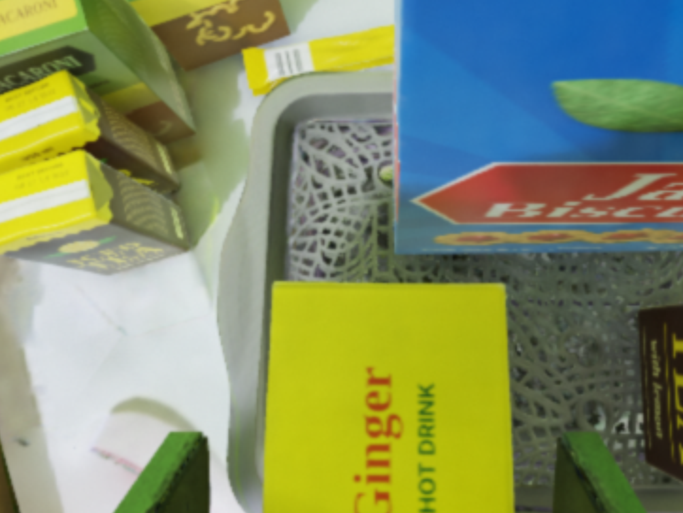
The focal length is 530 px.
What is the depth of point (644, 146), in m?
0.089
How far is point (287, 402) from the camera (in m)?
0.105
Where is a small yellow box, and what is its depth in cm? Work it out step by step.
Position in the image: (376, 502)
Edge pixels: (264, 454), (513, 456)
Size in pixels = sqrt((513 - 264)^2 + (456 - 454)^2) = 249 px
True size: about 4.9 cm
Distance = focal length * true size / size in pixels = 530 * 4.9 / 249 = 10.4 cm
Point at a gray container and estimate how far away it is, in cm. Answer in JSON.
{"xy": [253, 276], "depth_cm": 21.1}
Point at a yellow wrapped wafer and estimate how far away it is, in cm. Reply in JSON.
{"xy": [372, 44], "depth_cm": 39.2}
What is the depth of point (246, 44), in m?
0.409
